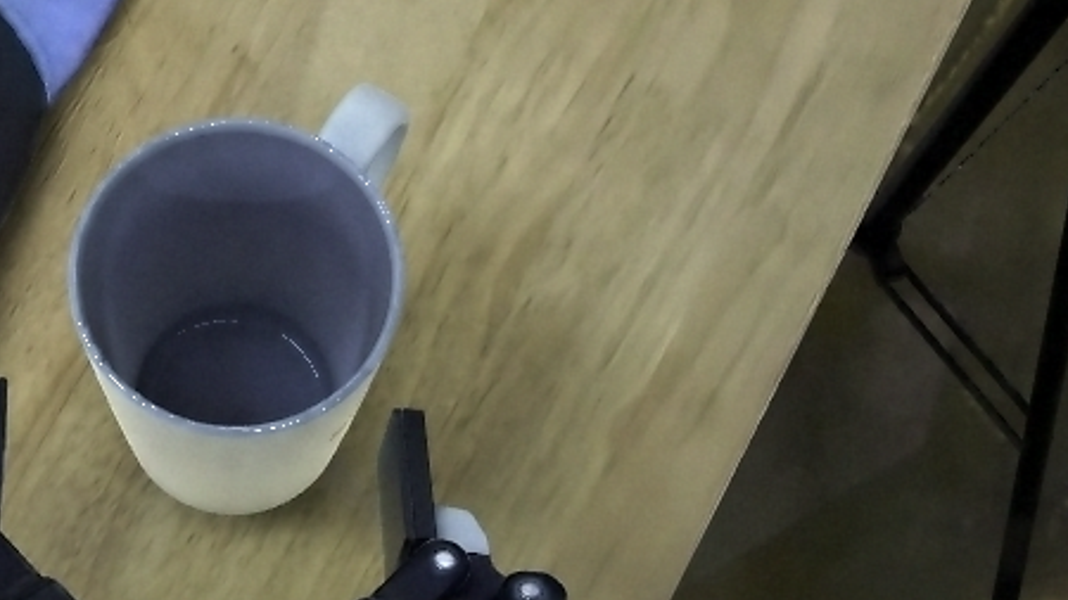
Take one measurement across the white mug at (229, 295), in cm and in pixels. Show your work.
True size ≈ 8.4 cm
Edge pixels: (69, 289), (403, 303)
Apparent size = √((403 - 69)² + (303 - 289)²) = 334 px
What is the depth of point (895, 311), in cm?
134.7
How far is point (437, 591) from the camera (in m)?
0.415
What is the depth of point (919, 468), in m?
1.328
